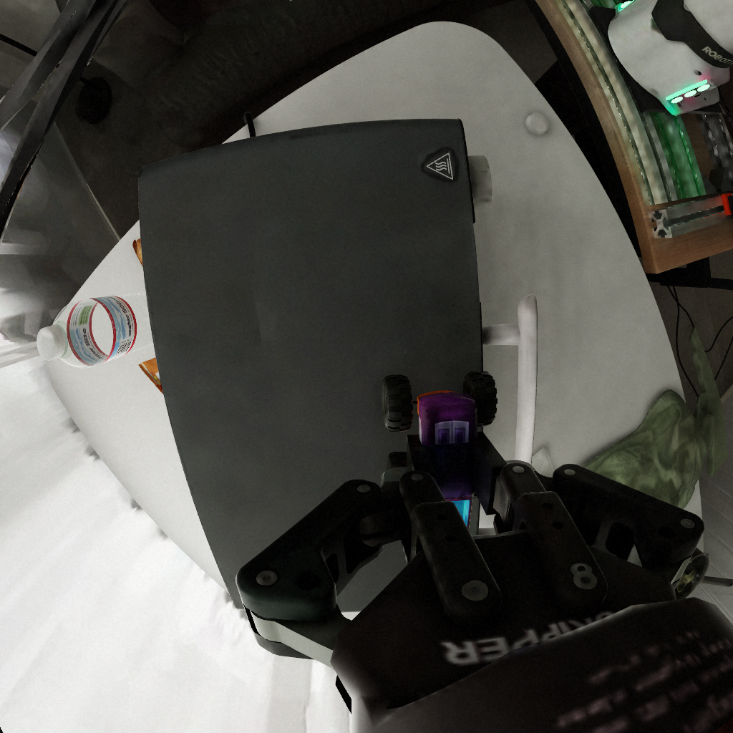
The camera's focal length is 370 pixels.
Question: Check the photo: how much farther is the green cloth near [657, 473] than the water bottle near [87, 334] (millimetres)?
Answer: Approximately 176 mm

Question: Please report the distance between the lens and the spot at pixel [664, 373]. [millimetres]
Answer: Approximately 425 mm

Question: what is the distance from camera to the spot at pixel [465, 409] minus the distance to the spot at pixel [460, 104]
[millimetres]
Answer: Approximately -198 mm

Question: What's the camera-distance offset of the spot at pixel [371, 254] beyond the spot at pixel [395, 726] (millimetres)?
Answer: Approximately 162 mm

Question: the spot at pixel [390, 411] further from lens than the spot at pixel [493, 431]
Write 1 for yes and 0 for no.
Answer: 0

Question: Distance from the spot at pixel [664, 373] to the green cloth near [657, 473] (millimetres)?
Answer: Approximately 150 mm

